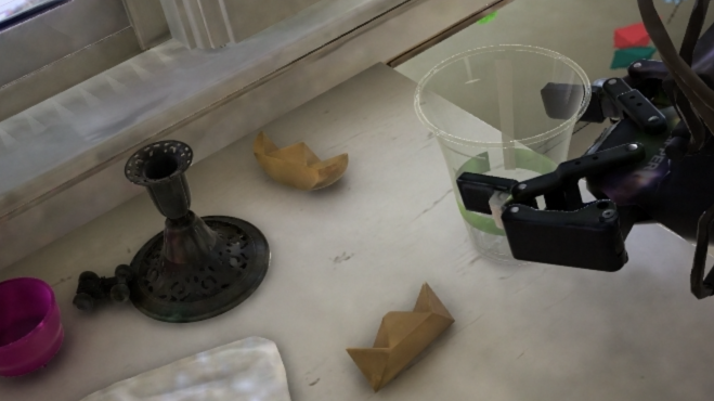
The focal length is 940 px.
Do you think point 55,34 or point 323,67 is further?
point 323,67

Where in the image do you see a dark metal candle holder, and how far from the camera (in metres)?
[183,230], 0.572 metres

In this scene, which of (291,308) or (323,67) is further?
(323,67)

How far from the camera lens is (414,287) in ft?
1.844

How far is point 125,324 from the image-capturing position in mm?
578

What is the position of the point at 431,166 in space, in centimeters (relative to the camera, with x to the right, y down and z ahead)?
(5.1, -2.3, 64.6)

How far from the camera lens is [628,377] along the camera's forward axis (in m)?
0.489

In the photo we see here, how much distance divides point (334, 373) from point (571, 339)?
132mm

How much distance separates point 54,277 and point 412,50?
1.110 feet

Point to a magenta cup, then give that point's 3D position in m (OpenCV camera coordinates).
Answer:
(29, 327), at (-0.203, 0.079, 0.584)

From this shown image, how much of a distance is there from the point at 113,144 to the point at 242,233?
10.1cm

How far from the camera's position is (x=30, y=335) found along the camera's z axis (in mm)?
533

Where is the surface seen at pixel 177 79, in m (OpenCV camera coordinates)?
(-0.124, -0.083, 0.646)

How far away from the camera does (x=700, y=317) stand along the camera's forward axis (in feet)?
1.677

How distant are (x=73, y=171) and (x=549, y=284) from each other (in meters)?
0.305

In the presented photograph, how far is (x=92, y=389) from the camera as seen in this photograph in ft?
1.779

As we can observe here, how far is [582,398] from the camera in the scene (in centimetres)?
48.4

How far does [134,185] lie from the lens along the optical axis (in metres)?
0.670

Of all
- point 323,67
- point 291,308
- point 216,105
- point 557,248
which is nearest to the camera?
point 557,248
